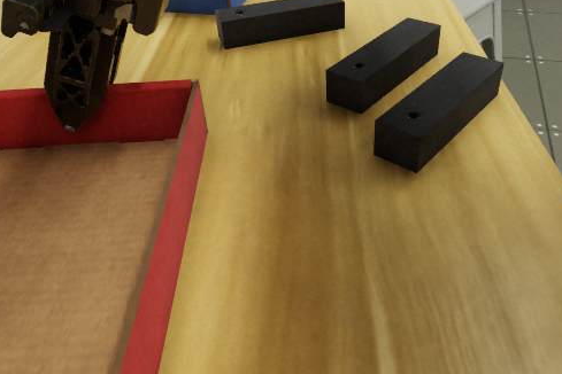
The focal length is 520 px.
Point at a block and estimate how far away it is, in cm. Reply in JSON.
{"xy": [371, 77], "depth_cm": 30.2}
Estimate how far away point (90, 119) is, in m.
0.282
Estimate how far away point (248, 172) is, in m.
0.269
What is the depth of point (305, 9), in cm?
39.2
